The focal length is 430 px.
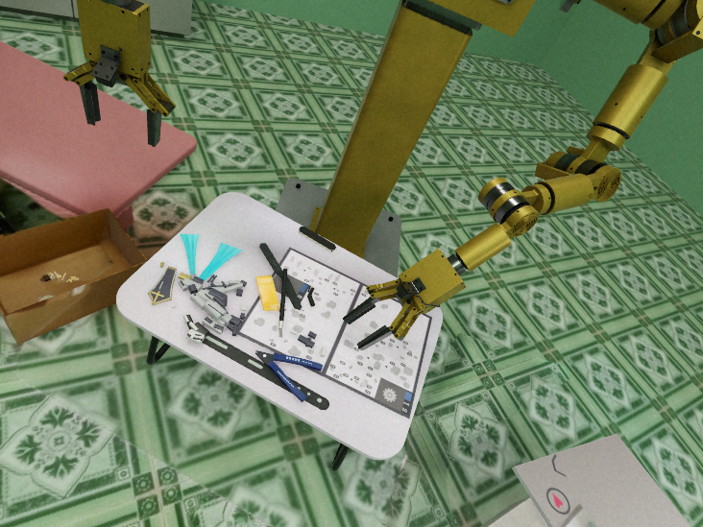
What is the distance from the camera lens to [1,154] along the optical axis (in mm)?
1210

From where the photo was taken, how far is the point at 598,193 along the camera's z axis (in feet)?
2.989

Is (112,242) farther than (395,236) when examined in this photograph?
No

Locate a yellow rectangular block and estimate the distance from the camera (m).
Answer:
(273, 302), 0.884 m

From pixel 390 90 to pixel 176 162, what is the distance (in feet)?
2.630

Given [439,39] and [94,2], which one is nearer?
[94,2]

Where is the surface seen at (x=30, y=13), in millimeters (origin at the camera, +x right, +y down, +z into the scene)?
(-1286, -1000, 1734)

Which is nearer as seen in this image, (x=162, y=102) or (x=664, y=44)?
(x=162, y=102)

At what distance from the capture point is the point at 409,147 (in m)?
1.094

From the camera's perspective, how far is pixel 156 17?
185.1cm

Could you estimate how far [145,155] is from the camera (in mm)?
1389

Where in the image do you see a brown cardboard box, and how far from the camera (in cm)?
(12, 287), 101.5 cm

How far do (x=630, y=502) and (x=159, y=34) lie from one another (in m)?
2.355

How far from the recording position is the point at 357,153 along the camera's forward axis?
1.124 metres

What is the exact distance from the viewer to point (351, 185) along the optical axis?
119.9cm

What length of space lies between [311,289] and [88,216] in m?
0.618

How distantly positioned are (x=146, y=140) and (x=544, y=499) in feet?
4.883

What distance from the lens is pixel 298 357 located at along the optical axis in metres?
0.824

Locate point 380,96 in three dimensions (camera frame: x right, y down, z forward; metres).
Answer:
(0.068, -0.386, 1.010)
